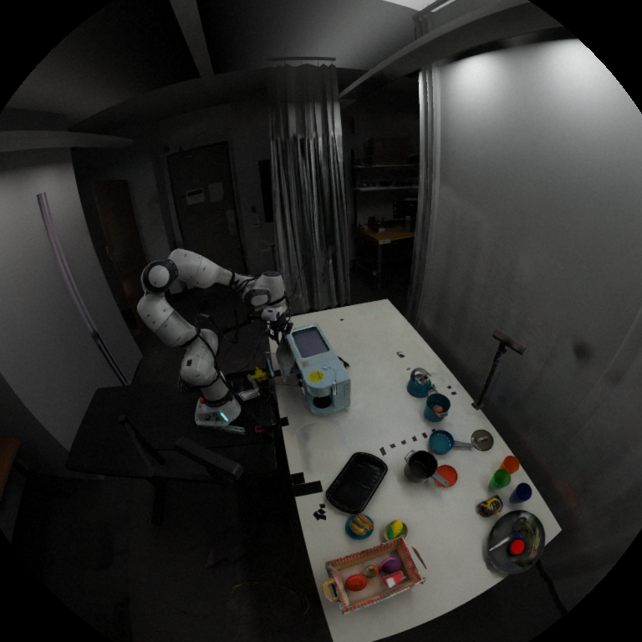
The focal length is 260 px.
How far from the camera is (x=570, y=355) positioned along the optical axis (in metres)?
0.750

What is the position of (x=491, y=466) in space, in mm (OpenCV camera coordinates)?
(697, 595, 800)

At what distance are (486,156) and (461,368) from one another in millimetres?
1306

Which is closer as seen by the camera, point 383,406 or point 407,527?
point 407,527

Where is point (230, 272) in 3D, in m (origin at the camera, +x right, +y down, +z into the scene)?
(-0.367, -0.198, 1.012)

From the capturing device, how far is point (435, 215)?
151.2 cm

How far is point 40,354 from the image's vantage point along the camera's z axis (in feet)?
3.598

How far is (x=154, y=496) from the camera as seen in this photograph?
1365 millimetres

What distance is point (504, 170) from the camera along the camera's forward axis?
0.881 metres

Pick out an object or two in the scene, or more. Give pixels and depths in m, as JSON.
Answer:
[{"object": "black rectangular pan", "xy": [352, 490], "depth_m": 0.827}, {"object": "teal shallow pan", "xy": [438, 444], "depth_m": 0.940}, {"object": "black pot", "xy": [422, 462], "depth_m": 0.877}, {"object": "light blue breakfast maker", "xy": [327, 398], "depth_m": 1.167}, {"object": "large grey plate", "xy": [496, 555], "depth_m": 0.495}, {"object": "teal pot", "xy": [437, 396], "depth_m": 1.082}]

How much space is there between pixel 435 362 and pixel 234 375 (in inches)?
43.45

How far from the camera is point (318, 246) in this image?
2.759 metres

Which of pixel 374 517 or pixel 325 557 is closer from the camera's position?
pixel 325 557

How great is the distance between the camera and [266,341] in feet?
9.443

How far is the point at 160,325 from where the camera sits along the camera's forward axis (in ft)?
2.478

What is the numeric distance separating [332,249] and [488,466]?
2.541m

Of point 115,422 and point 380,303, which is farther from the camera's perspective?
point 380,303

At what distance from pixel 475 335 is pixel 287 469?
4.980 ft
